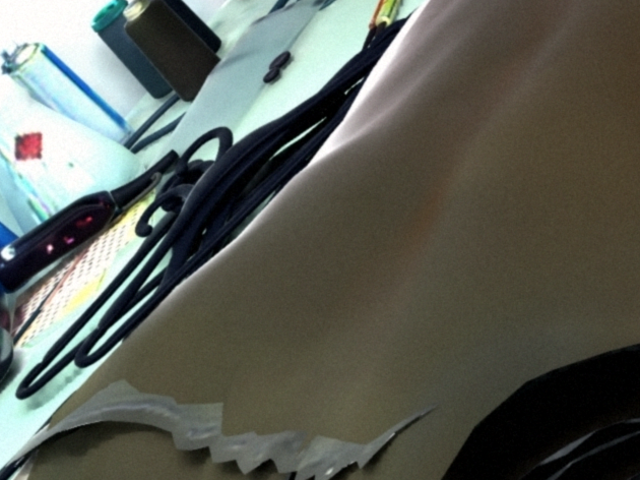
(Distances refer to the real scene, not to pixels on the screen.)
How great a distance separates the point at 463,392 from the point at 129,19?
3.630 feet

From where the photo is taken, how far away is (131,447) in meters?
1.040

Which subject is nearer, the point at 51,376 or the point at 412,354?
the point at 412,354

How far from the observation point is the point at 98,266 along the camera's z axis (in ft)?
5.746

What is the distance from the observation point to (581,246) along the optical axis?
3.055 feet

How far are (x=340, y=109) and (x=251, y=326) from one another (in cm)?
51.9

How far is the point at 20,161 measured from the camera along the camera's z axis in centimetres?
182.2

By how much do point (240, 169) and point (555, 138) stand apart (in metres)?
0.593

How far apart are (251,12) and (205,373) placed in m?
1.050

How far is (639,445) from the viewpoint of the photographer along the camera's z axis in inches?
36.97

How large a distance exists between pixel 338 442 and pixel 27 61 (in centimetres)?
111.1

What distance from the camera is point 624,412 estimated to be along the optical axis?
0.905 m

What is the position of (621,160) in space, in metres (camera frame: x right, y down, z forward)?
(0.138, -0.037, 0.976)

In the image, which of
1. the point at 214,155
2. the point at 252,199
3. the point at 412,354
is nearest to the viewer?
the point at 412,354

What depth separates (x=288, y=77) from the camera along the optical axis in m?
1.787

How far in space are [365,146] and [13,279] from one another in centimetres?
76.3

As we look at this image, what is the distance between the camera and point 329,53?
5.758ft

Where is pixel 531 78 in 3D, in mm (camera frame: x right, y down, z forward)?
(105, -80, 1060)

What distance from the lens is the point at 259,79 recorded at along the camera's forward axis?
182.3cm

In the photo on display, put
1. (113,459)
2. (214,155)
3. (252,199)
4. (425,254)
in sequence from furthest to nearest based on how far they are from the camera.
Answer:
(214,155)
(252,199)
(113,459)
(425,254)

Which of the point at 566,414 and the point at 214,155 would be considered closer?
the point at 566,414

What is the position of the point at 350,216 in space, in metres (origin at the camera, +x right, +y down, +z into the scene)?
(0.015, -0.012, 1.041)

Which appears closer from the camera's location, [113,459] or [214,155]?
[113,459]
